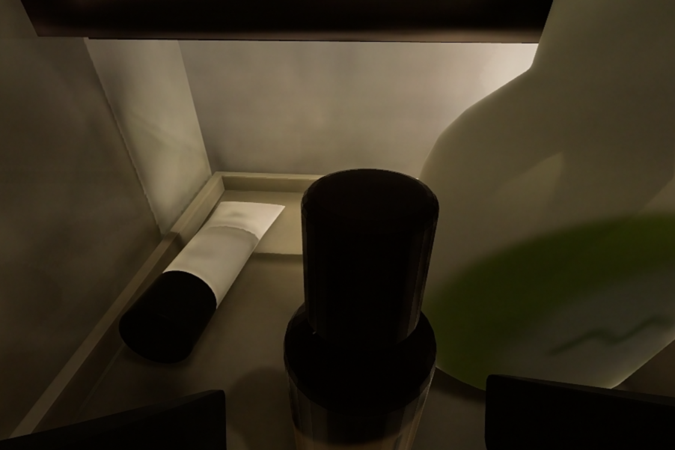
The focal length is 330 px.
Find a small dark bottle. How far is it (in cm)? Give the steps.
Pixel: (339, 432)
Edge pixels: (288, 389), (425, 399)
Size in the image = sqrt((425 - 288)^2 + (399 - 389)^2) = 137 px
True size: about 2.7 cm
Depth = focal length * true size / size in the image = 330 * 2.7 / 137 = 6.5 cm
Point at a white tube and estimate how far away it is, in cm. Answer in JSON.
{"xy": [209, 257], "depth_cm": 12.8}
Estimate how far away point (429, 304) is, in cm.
9.5
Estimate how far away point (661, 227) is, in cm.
6.2
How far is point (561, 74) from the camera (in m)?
0.066
